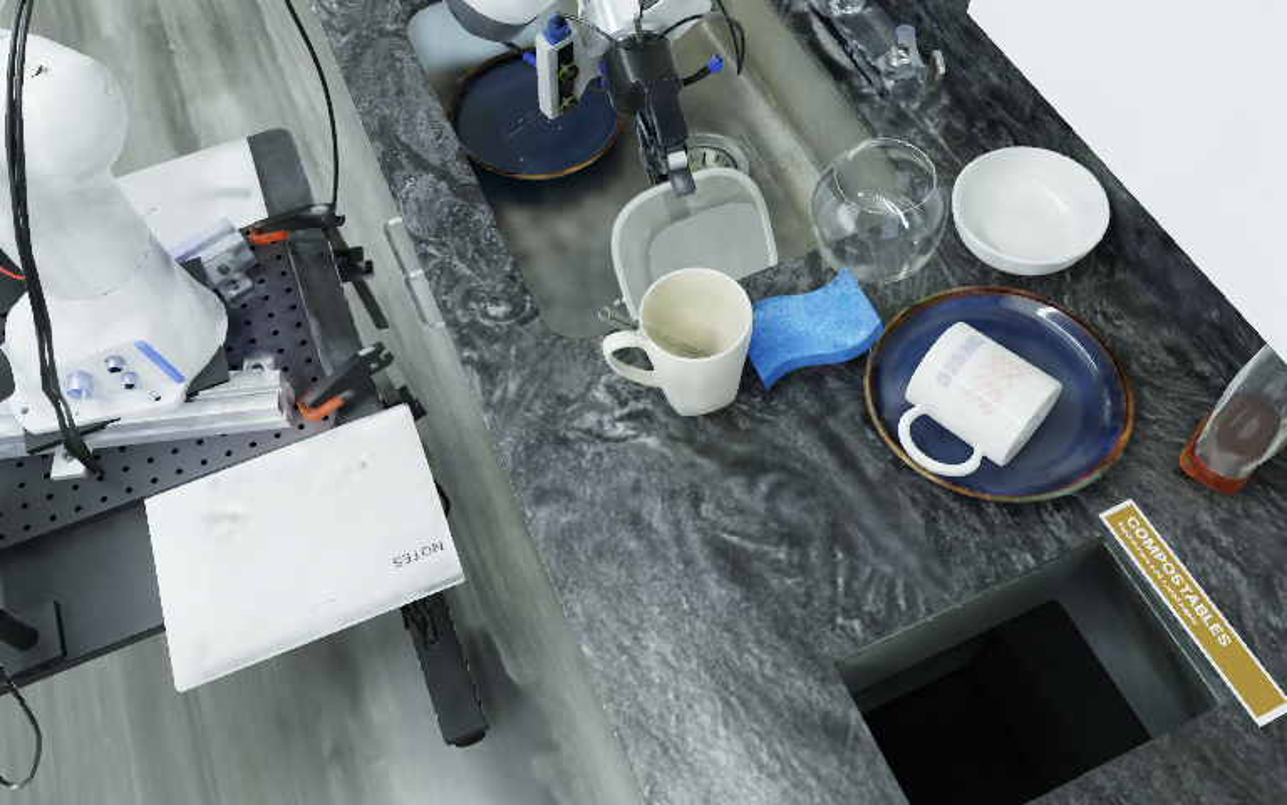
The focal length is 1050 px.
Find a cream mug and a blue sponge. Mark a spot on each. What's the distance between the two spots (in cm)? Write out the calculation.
Cream mug: at (711, 309), depth ≈ 91.6 cm
Blue sponge: at (781, 329), depth ≈ 93.0 cm
Offset in the image plane ≈ 6.5 cm
Depth offset = 93.0 - 91.6 = 1.4 cm
Distance = √(offset in the image plane² + depth offset²) = √(6.5² + 1.4²) = 6.6 cm
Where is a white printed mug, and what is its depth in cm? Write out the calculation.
Location: (964, 376)
Edge pixels: (932, 471), (1007, 350)
Span in the image = √((1007 - 932)² + (471 - 350)²) = 142 px
Real span ≈ 11.4 cm
Distance from the camera = focal length · real span / span in the image = 1050 · 11.4 / 142 = 84.3 cm
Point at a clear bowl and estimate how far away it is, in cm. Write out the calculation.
Location: (897, 197)
Edge pixels: (878, 139), (878, 283)
Span in the image = 283 - 139 = 144 px
Real span ≈ 13.1 cm
Distance from the camera = focal length · real span / span in the image = 1050 · 13.1 / 144 = 95.5 cm
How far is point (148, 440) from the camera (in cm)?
107.6
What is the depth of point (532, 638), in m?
1.734
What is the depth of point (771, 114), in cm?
129.3
